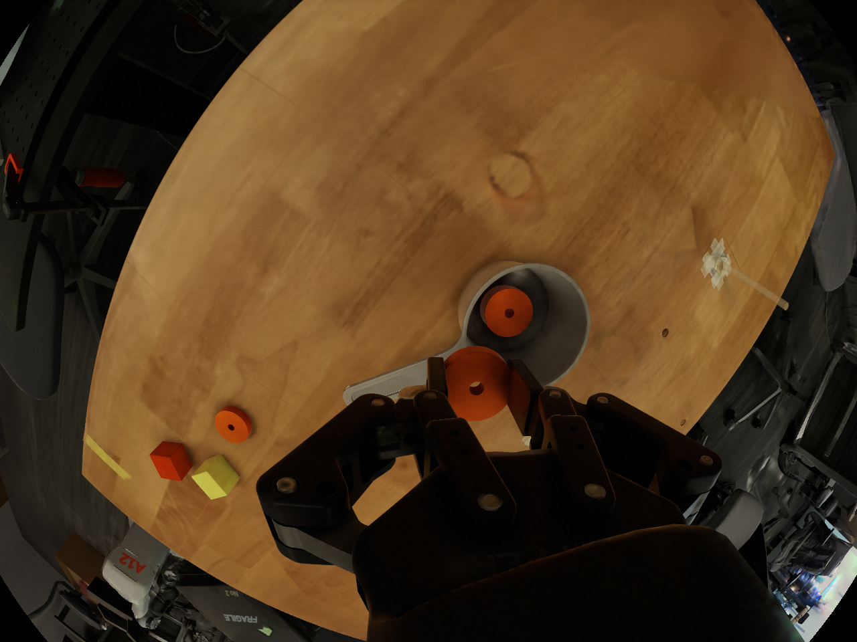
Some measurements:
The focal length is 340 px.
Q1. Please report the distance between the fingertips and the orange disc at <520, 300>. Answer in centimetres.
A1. approximately 9.3 centimeters

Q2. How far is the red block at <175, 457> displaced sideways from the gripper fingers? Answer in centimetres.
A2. left by 28.3 centimeters

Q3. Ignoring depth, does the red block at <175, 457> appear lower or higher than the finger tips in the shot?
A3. lower

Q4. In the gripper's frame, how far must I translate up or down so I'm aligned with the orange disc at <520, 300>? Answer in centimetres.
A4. up by 2.0 centimeters

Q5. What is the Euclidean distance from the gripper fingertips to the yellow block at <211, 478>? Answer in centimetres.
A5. approximately 28.7 centimeters

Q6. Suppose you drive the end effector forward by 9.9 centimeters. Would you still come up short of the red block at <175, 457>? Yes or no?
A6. no

